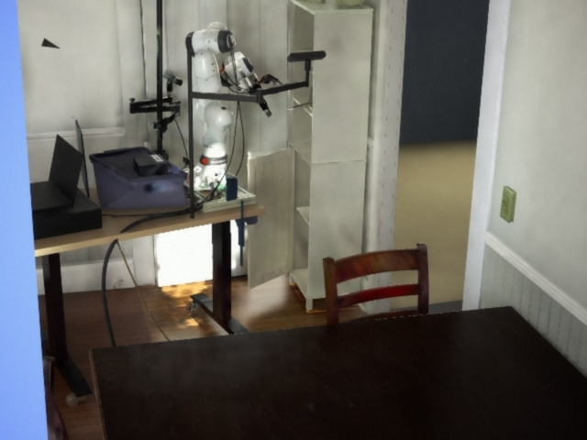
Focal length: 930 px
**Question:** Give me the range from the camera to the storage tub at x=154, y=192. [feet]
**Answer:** 13.4

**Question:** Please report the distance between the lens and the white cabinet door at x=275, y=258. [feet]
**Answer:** 16.7

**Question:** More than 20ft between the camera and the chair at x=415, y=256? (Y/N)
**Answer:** N

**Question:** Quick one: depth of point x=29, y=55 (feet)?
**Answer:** 15.1

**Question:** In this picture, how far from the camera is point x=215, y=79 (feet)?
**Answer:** 13.6

